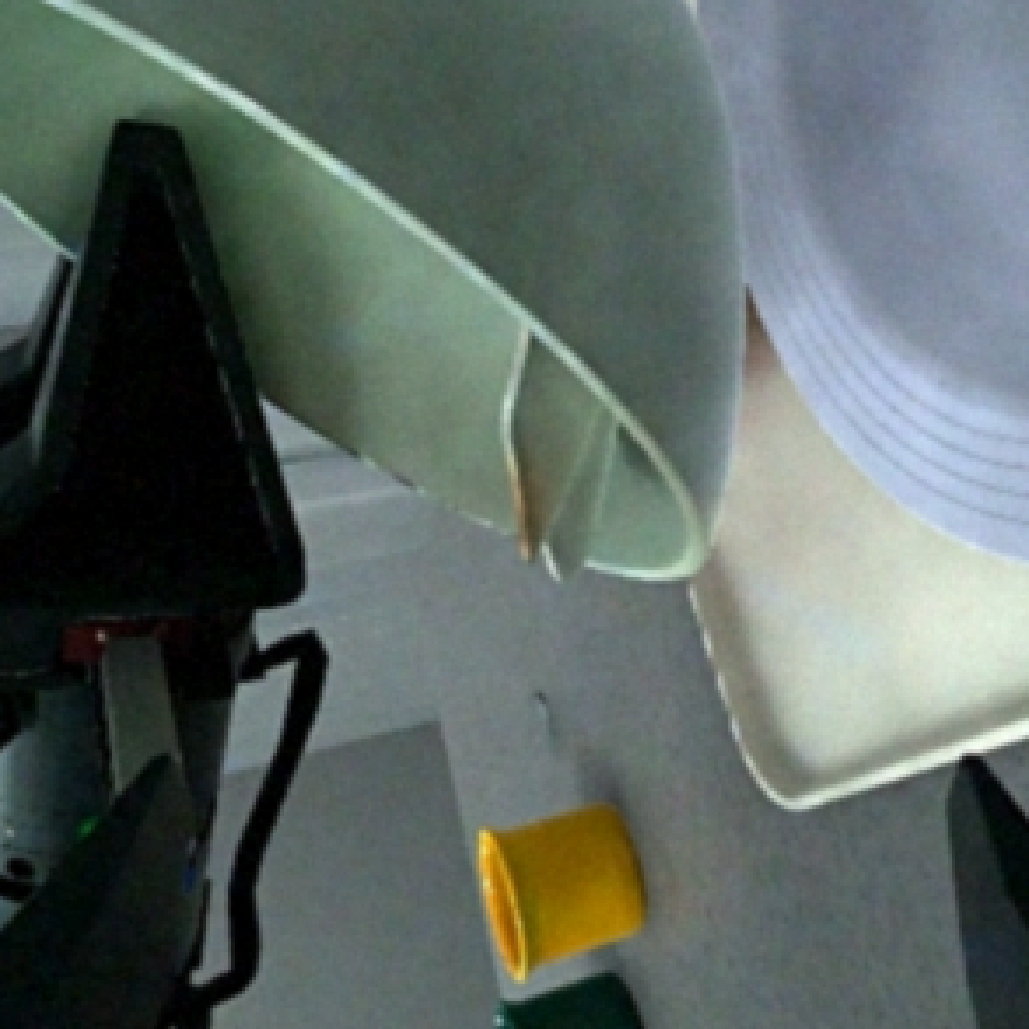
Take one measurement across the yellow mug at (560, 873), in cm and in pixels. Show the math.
Actual size ≈ 6.8 cm
Opposite edges: (547, 819), (580, 951)
Size in pixels = √((580 − 547)² + (951 − 819)²) = 136 px
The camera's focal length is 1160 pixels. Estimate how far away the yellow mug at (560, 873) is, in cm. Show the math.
Depth = focal length × actual size ÷ size in pixels = 1160 × 6.8 ÷ 136 = 58.0 cm
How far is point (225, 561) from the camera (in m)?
0.21
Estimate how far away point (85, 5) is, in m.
0.10
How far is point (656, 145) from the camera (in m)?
0.13
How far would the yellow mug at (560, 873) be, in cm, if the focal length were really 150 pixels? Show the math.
Depth = focal length × actual size ÷ size in pixels = 150 × 6.8 ÷ 136 = 7.5 cm
